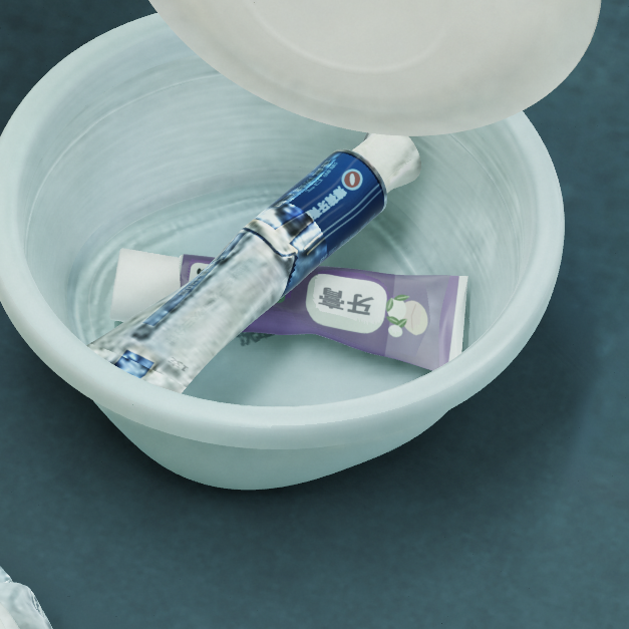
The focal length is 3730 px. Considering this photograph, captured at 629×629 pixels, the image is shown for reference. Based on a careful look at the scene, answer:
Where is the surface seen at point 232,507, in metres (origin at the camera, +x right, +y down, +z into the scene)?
(-0.037, 0.088, 1.696)

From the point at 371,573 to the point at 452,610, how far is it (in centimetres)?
4.1

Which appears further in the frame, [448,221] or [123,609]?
[448,221]

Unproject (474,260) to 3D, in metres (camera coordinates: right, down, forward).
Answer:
(0.075, -0.026, 1.756)

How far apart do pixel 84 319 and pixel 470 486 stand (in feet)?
0.658

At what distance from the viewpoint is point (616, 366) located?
175.7 cm

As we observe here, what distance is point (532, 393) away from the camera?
174.5 cm

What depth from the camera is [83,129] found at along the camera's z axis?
1.747 m

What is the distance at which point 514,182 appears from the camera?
1717 millimetres

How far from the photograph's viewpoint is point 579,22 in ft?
5.049

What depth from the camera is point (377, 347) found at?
1730 millimetres

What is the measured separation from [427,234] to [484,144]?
0.066 metres

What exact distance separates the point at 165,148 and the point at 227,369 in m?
0.120

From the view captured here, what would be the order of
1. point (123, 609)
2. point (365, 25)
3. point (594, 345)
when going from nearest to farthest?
1. point (365, 25)
2. point (123, 609)
3. point (594, 345)

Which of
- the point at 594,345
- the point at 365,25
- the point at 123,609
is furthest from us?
the point at 594,345

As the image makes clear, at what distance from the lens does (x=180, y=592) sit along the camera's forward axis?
1665mm

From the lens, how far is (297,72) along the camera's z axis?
158.2 centimetres

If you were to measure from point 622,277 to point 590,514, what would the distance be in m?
0.144

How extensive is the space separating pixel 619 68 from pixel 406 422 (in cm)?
33.4

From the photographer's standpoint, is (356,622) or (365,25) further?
(356,622)

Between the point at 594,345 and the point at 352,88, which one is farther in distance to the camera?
the point at 594,345

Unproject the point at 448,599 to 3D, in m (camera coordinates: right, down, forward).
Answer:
(0.060, 0.127, 1.668)

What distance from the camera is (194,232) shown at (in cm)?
179.2
